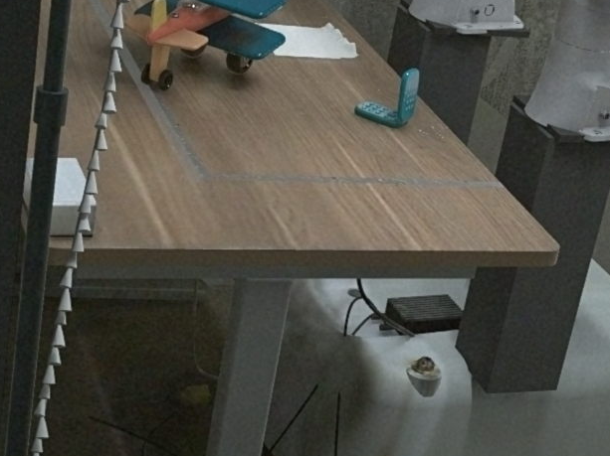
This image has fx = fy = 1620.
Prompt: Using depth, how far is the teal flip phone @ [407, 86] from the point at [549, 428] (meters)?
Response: 0.8 m

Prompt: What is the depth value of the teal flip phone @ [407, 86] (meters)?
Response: 2.5 m

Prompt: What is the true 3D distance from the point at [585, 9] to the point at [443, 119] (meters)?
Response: 0.6 m

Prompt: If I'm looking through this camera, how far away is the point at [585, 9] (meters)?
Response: 2.6 m

